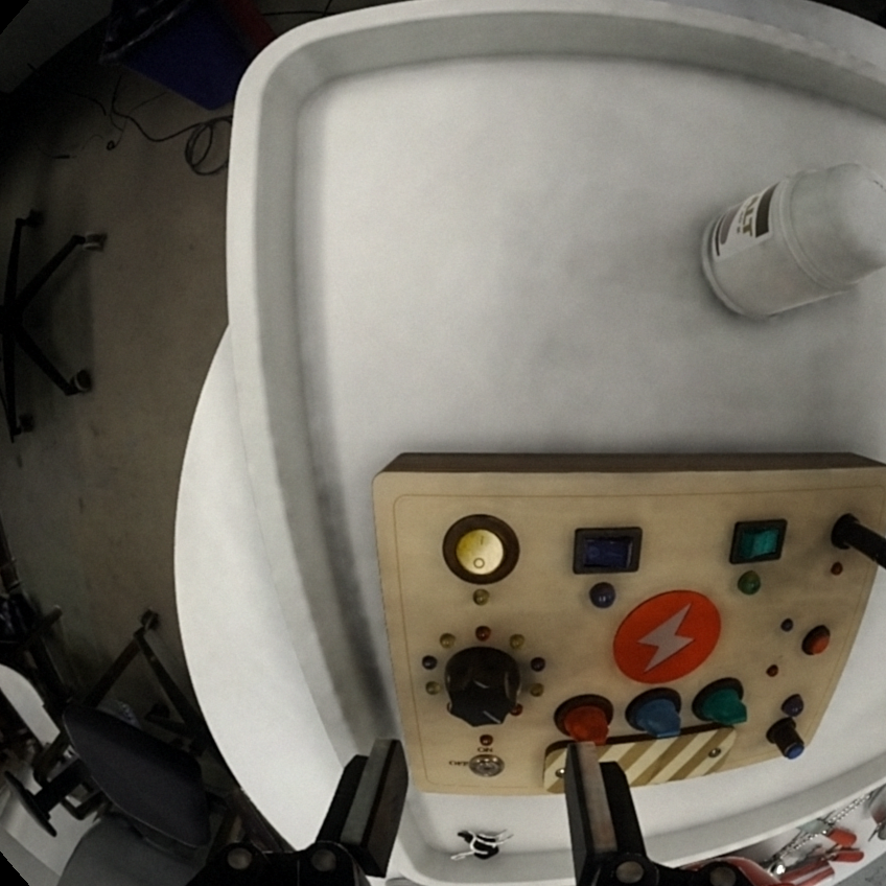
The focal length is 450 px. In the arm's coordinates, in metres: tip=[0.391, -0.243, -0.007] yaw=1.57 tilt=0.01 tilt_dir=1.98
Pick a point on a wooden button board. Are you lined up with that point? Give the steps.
Wooden button board: at (703, 659)
Going straight down, the gripper lands at: (487, 710)
Error right in the image ≈ 0.078 m
Error up in the image ≈ 0.002 m
Image right, in the arm's axes = (cos(yaw), sin(yaw)) = (cos(1.57), sin(1.57)) = (0.001, 1.000)
Image up, in the arm's axes = (-sin(yaw), cos(yaw)) = (-1.000, 0.001)
Move = error right × image right + error up × image up = 0.078 × (0.001, 1.000) + 0.002 × (-1.000, 0.001) = (-0.002, 0.078) m
New position = tip + move = (0.391, -0.243) + (-0.002, 0.078) = (0.389, -0.165) m
Length of the move = √((-0.002)² + 0.078²) = 0.078 m
Lined up (within 0.02 m)? 0.078 ≥ 0.02, so no
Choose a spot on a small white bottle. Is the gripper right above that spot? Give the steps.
Small white bottle: at (789, 225)
Going straight down, the gripper lands at: (487, 710)
Error right in the image ≈ 0.083 m
Error up in the image ≈ 0.145 m
Image right, in the arm's axes = (cos(yaw), sin(yaw)) = (cos(1.57), sin(1.57)) = (0.001, 1.000)
Image up, in the arm's axes = (-sin(yaw), cos(yaw)) = (-1.000, 0.001)
Move = error right × image right + error up × image up = 0.083 × (0.001, 1.000) + 0.145 × (-1.000, 0.001) = (-0.145, 0.083) m
New position = tip + move = (0.391, -0.243) + (-0.145, 0.083) = (0.246, -0.160) m
Length of the move = √((-0.145)² + 0.083²) = 0.167 m
Lined up (within 0.02 m)? 0.167 ≥ 0.02, so no
